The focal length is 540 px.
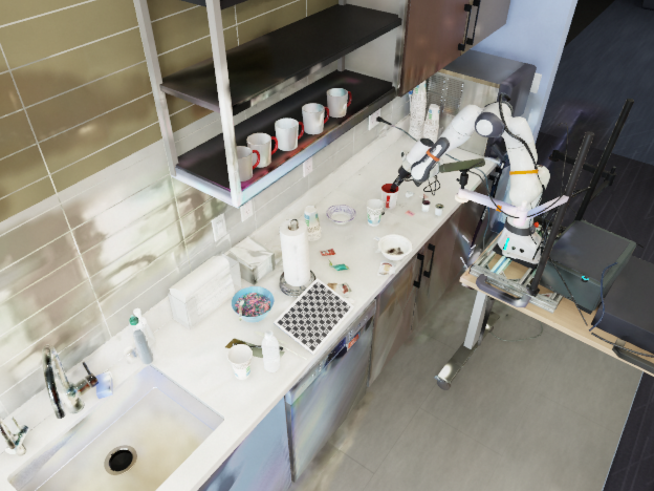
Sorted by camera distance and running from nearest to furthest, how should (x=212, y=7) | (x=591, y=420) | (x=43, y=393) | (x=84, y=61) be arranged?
(x=212, y=7)
(x=84, y=61)
(x=43, y=393)
(x=591, y=420)

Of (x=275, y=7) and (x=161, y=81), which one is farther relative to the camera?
(x=275, y=7)

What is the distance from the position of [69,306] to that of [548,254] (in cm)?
178.1

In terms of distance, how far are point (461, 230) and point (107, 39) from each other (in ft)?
7.313

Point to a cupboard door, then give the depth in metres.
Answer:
(466, 228), 3.266 metres

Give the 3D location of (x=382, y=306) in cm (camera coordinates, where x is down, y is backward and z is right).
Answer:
(28.7, -254.8, 25.8)

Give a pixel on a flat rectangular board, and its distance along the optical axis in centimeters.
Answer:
[329, 306], 223.7 centimeters

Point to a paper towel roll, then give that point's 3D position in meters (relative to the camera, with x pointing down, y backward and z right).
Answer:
[291, 258], at (0.053, -2.216, -0.143)

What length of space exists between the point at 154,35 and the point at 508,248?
1.720 meters

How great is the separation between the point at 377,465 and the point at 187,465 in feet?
3.939

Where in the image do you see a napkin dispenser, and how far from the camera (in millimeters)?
(264, 261), 2369 millimeters

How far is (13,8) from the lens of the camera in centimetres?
129.9

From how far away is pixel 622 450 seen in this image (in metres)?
2.722

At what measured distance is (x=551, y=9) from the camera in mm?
3014

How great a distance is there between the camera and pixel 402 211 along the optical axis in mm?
2793

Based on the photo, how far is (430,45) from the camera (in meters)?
2.478

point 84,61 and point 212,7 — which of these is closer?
point 212,7

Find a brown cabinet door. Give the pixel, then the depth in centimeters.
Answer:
(444, 14), 247.5 centimeters

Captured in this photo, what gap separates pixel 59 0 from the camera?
1379 millimetres

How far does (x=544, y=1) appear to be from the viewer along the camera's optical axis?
3.013m

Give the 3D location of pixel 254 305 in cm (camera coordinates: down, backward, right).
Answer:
(24.7, -222.8, -29.9)

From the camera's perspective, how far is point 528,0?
305.8 cm

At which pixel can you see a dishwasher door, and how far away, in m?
(306,407), 2.230 m
